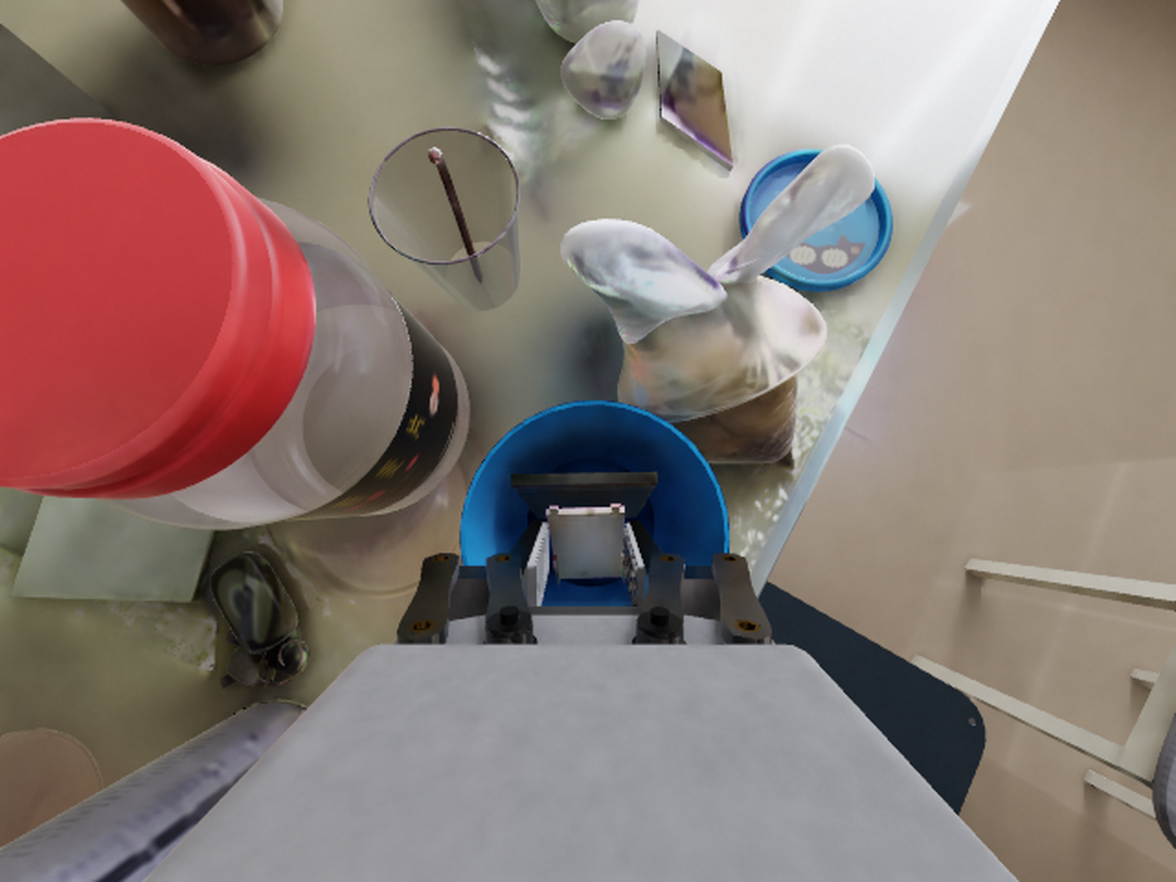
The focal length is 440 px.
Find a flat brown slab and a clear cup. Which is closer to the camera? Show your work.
Flat brown slab: at (699, 85), depth ≈ 36.0 cm
Clear cup: at (423, 182), depth ≈ 28.4 cm
Comparison: 28.4 < 36.0
Closer to the camera: clear cup
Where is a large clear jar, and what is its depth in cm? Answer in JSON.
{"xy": [366, 405], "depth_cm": 17.7}
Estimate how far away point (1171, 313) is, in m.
1.141
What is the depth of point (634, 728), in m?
0.064
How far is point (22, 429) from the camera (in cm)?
12.2
